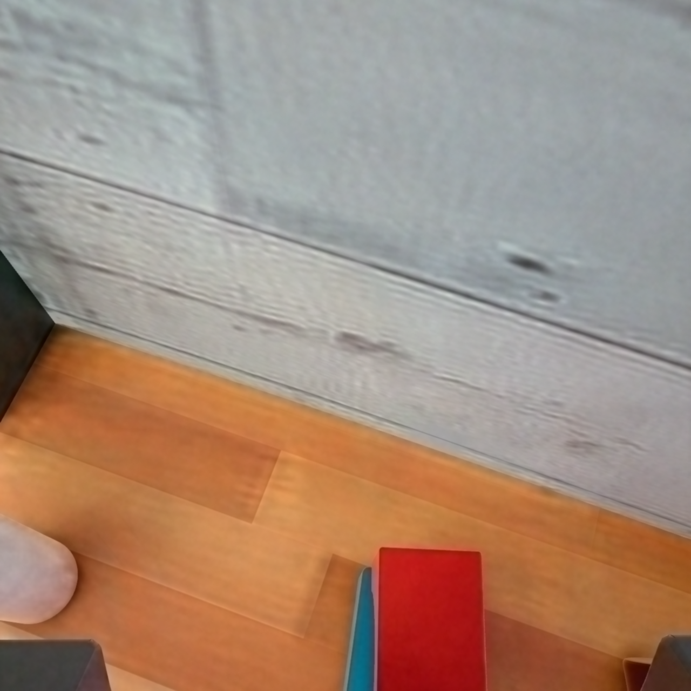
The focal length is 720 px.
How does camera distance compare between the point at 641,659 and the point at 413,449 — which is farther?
the point at 413,449

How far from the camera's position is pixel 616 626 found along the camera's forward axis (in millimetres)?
256

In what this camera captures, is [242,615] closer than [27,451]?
Yes

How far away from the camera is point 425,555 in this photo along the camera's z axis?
206mm

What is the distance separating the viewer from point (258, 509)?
0.882 feet

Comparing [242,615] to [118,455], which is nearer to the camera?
[242,615]

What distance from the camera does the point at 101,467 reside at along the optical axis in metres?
0.273

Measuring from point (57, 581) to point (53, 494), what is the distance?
0.135ft

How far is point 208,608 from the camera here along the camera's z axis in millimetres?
254

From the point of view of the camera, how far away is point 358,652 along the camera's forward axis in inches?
8.79

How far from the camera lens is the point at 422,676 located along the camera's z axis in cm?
19.4

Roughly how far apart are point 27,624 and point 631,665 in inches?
8.00

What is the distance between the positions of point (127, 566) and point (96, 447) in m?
0.047

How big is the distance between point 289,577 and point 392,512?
0.044m

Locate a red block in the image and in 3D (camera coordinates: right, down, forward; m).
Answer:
[428, 620], at (0.023, 0.076, 0.199)

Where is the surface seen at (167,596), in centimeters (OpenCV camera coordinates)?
(-6.3, 8.9, 25.5)

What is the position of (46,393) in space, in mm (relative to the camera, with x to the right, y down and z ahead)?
(-117, 19, 284)

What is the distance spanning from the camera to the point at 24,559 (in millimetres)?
209
